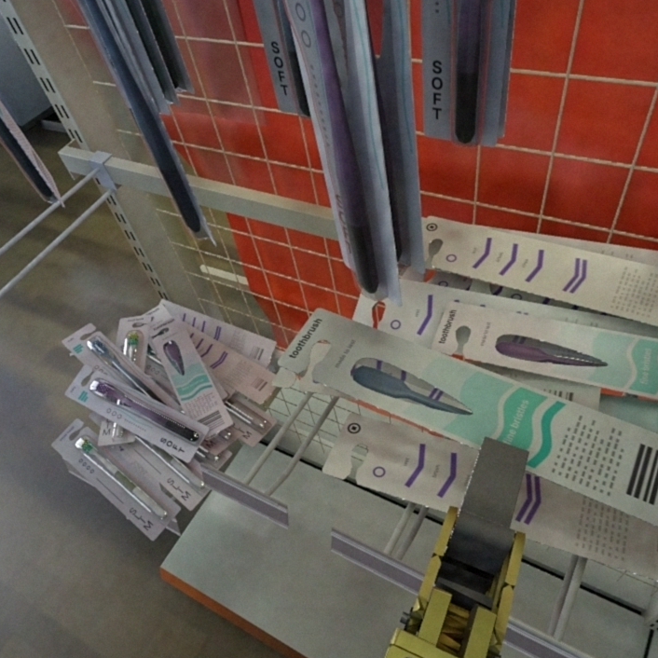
Q: quick q: point (547, 164) farther from cam than the toothbrush packet at (335, 9)?
A: Yes
Q: Tell me how far it is between point (524, 174) and the toothbrush packet at (335, 9). Use a full sentence.
A: Point (524, 174) and the toothbrush packet at (335, 9) are 15.8 inches apart.
Q: Say how much deeper point (361, 587) sits than point (524, 174). Use a full sentence.
A: Subtracting the depth of point (524, 174) from that of point (361, 587) gives 20.5 inches.
Q: So how far is point (547, 164) from point (410, 553)? Use a full sentence.
A: Taking depth into account, point (547, 164) and point (410, 553) are 32.7 inches apart.
Q: Point (155, 572) vs point (254, 602): is the first one nearer the camera?
A: No
Q: I want to know how far point (410, 553) is from the camera. Use a full sentence.
A: Seen from the camera, point (410, 553) lies at a depth of 43.8 inches.
Q: Tell me the distance between the camera and point (314, 257). Use a full sentence.
A: In this image, the depth of point (314, 257) is roughly 32.1 inches.
